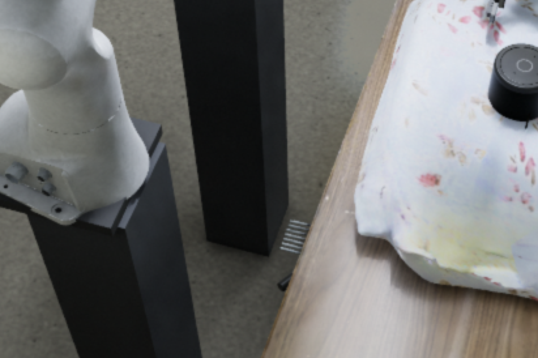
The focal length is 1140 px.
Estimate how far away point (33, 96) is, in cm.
128.2
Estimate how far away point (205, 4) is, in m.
1.835
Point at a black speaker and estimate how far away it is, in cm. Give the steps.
Location: (519, 92)
Edge pixels: (510, 118), (530, 44)
Size in the image = sqrt((530 - 510)^2 + (118 - 44)^2) = 77 px
Physical size ≈ 10.0 cm
Distance from the camera = focal length * physical size / size in the image = 1140 * 10.0 / 77 = 148.1 cm
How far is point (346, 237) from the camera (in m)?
1.443
